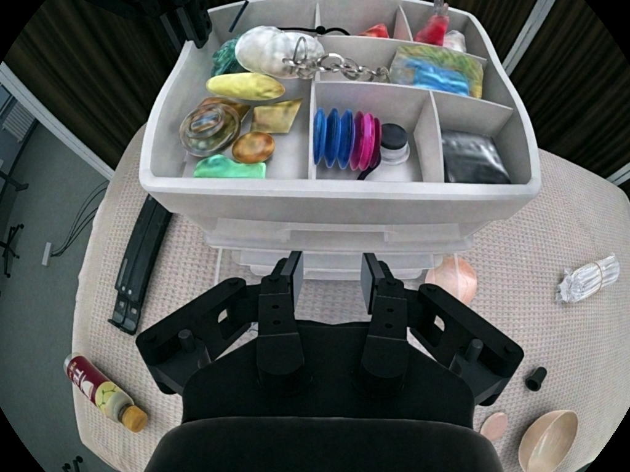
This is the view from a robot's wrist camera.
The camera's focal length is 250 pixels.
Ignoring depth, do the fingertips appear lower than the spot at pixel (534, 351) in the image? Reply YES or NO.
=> NO
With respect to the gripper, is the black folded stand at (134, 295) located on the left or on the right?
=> left
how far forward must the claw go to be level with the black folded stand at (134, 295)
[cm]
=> 8.9
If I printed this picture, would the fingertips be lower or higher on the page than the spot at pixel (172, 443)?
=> higher
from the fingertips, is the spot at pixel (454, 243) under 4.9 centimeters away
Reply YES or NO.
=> NO
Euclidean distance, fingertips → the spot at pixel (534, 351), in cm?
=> 35.8
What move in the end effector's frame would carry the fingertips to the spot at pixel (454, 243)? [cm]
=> 9.2 right, then 1.1 up, then 2.4 forward
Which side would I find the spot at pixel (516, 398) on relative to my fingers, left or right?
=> right
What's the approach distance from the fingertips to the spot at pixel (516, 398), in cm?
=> 1.5
